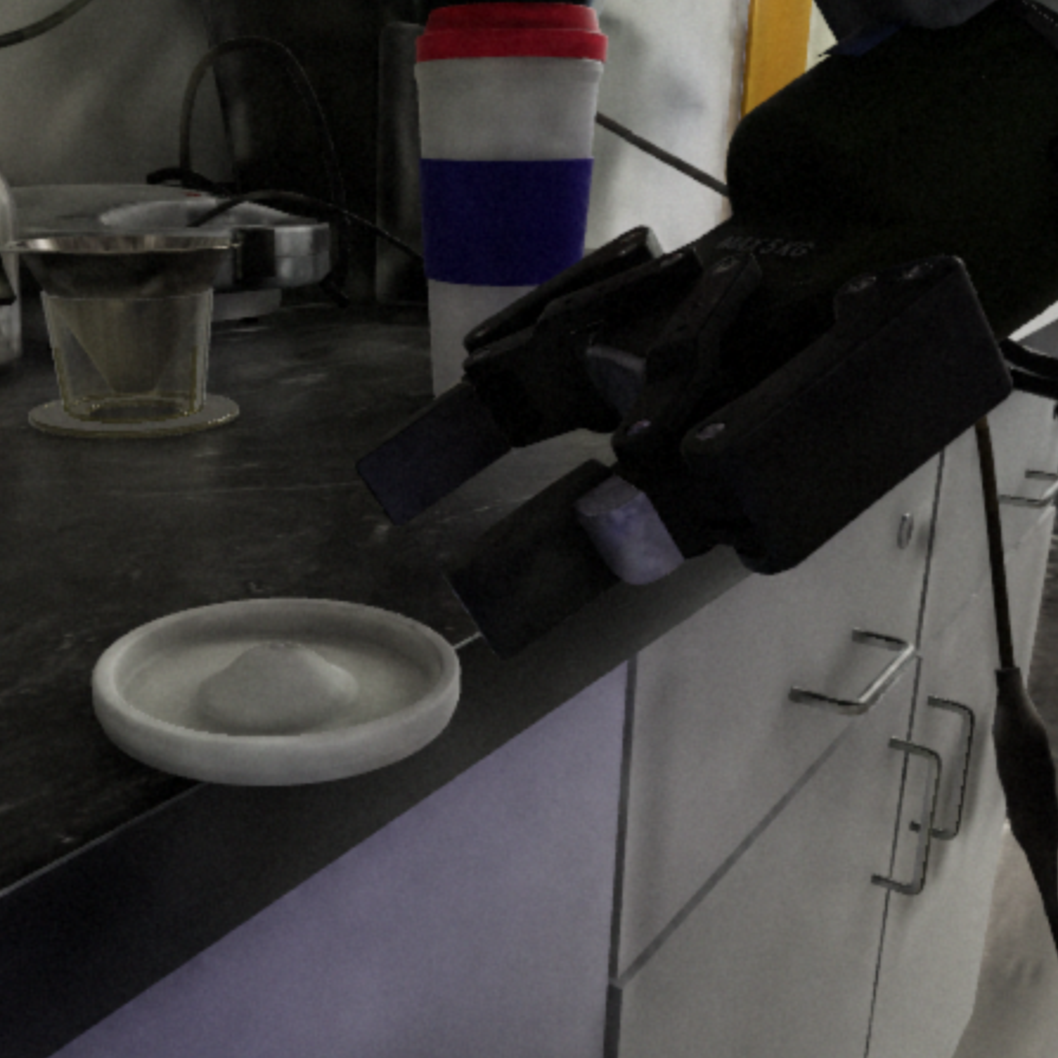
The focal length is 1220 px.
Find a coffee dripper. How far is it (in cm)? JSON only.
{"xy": [140, 344], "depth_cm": 53.9}
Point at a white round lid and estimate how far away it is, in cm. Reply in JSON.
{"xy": [337, 668], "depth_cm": 28.7}
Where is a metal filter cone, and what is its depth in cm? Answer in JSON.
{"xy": [114, 263], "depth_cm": 51.8}
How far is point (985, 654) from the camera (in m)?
0.986
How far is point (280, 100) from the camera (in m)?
0.977
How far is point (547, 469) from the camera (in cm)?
48.7
